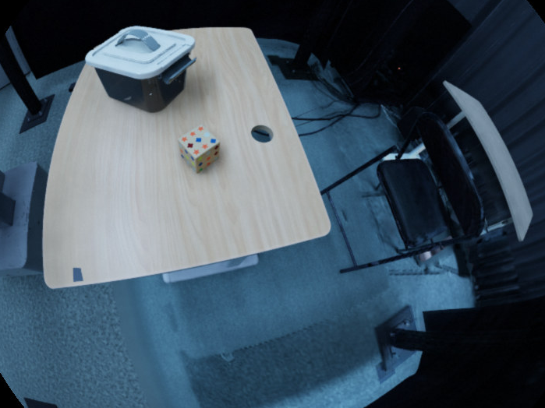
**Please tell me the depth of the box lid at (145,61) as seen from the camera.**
0.317 metres

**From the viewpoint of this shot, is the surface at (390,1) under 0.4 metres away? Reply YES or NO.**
NO

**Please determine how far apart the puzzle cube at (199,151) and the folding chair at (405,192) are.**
0.741 metres

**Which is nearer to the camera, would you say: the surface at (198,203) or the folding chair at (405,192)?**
the surface at (198,203)

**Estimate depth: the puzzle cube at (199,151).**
0.363 metres

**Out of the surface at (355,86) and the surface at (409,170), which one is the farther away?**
the surface at (355,86)

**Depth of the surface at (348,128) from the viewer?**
1.435 metres

